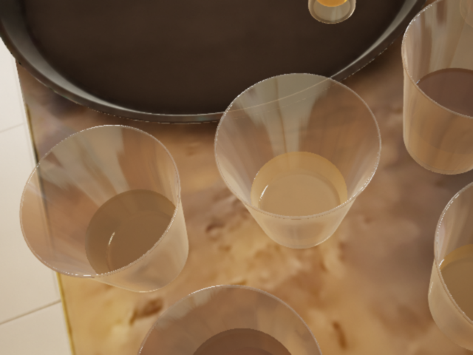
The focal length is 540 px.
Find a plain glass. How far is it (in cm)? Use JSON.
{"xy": [97, 180], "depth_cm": 29.6}
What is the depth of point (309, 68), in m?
0.367
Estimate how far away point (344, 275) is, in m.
0.306
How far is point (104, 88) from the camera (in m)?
0.381
